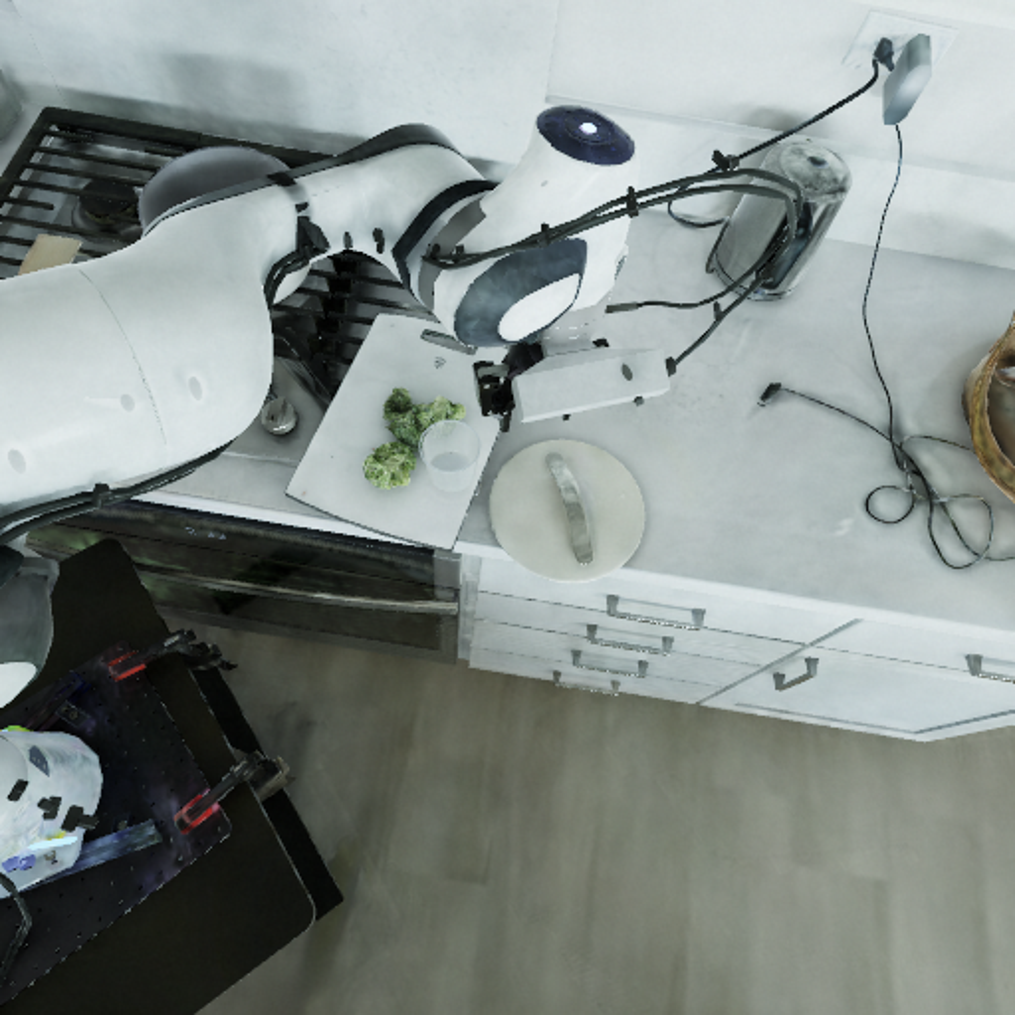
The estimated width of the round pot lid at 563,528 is 7.9 inches.
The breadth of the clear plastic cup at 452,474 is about 2.7 inches.
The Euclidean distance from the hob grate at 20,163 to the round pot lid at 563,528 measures 37.5 inches.
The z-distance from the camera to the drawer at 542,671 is 62.0 inches.
